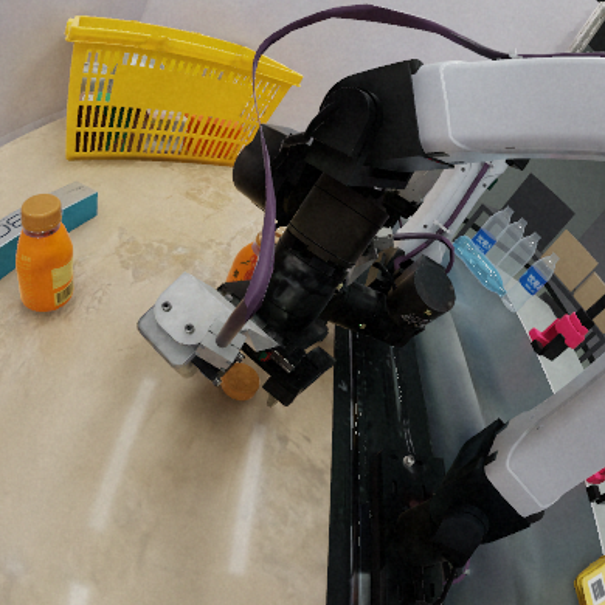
How far is the orange bottle located at 42,261 from me, looking through this camera? Answer in inches. Tell me briefly.
10.2 in.
Calculate the distance from the orange bottle located at 42,261 to the yellow plastic basket located at 183,93. Answer in inches. Answer in a sentence.
I'd say 16.6 in.
Please tell me the depth of the yellow plastic basket located at 183,93 as seen from the camera. Answer in inches. Answer in a sentence.
It's 20.5 in away.
